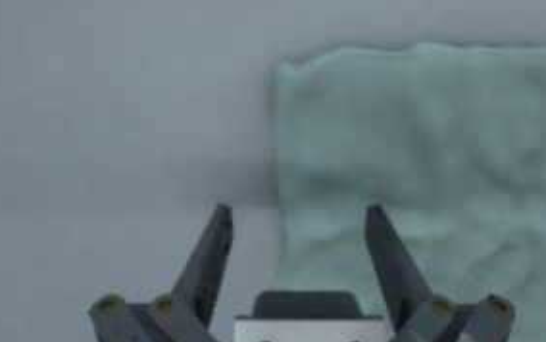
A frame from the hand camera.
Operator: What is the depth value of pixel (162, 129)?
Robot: 197 mm
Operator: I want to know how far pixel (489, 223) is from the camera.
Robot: 197 mm
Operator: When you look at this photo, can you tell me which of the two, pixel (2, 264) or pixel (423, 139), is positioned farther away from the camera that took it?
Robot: pixel (2, 264)
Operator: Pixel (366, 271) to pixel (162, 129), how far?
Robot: 160 mm
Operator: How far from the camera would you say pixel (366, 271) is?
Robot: 225 mm
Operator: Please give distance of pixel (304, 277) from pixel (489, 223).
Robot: 123 mm
